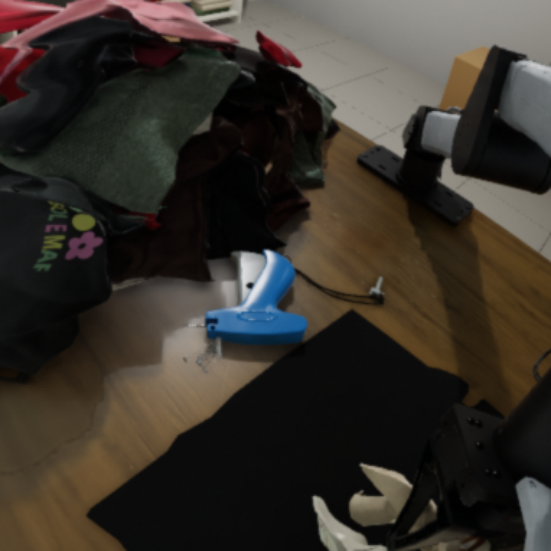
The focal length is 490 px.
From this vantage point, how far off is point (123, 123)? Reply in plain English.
Roughly 0.436 meters.
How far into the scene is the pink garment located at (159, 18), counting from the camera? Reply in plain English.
It's about 0.460 meters away.
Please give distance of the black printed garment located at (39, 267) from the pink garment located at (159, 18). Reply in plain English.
roughly 0.296 meters
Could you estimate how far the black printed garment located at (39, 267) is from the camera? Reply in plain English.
Somewhere near 0.369 meters.
